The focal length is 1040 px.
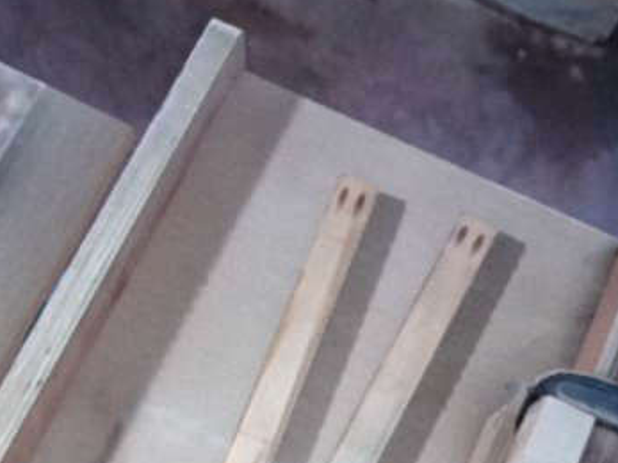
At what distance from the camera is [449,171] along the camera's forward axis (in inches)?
46.27

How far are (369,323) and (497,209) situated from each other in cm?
19.8

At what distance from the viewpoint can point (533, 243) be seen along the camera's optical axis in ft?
3.78

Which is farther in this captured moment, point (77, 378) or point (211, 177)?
point (211, 177)

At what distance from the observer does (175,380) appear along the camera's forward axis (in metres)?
1.08

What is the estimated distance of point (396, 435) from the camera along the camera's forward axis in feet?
3.52

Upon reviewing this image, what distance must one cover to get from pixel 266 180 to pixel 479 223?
240mm

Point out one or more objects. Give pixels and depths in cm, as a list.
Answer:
- wooden block (533, 456): 89.4 cm

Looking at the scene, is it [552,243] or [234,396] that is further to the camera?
[552,243]

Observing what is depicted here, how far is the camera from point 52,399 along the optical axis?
1.03 metres

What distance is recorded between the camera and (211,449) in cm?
105.9

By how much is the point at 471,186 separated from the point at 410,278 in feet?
0.43

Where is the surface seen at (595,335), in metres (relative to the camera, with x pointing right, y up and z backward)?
(0.297, -0.108, -1.072)

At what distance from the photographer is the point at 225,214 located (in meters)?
1.15

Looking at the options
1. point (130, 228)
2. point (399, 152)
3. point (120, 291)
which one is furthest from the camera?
point (399, 152)

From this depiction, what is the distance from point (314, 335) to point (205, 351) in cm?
12.0

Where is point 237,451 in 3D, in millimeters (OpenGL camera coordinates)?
(-71, -218, -1019)

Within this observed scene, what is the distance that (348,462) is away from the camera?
1.02 metres
